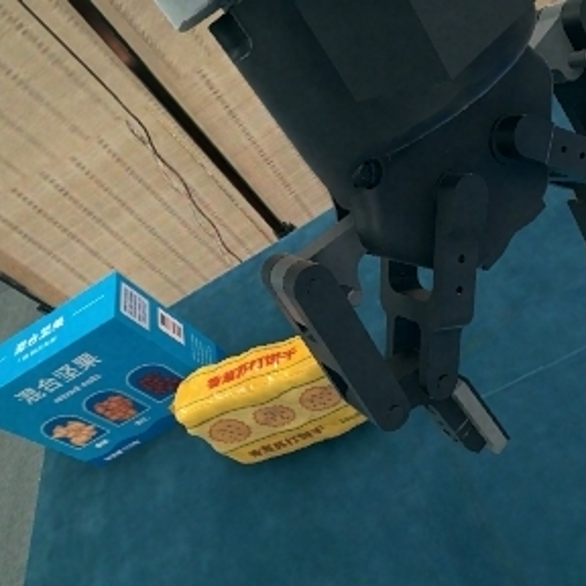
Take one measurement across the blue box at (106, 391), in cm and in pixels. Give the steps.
True size ≈ 15.0 cm
Edge pixels: (22, 329), (162, 433)
Size in pixels = √((162 - 22)² + (433 - 329)²) = 174 px
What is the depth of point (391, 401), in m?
0.16
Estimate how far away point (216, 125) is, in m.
1.00
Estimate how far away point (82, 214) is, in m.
1.01
